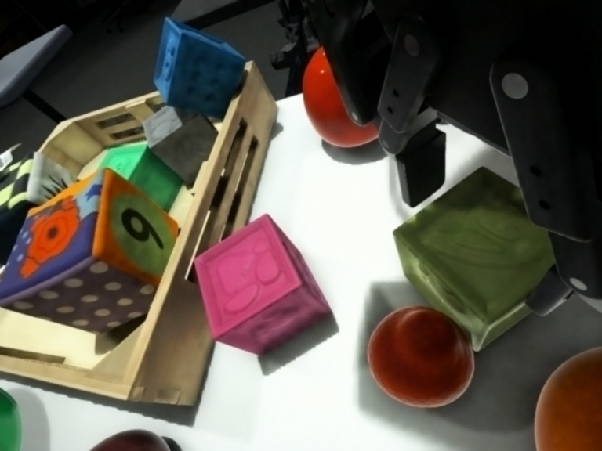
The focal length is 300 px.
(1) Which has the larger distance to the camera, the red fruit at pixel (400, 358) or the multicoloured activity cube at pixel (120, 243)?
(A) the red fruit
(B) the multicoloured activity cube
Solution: (B)
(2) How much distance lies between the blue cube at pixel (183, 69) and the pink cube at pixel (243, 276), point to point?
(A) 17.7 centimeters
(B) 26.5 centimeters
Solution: (A)
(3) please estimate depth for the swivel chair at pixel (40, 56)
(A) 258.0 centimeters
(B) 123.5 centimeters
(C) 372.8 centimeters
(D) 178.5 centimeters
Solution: (B)
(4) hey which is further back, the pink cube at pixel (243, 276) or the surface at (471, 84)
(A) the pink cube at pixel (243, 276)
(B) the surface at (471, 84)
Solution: (A)
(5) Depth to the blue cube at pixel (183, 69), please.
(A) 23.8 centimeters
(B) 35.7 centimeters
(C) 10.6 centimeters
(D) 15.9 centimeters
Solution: (A)
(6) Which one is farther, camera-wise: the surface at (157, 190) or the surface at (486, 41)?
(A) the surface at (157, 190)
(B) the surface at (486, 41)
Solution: (A)
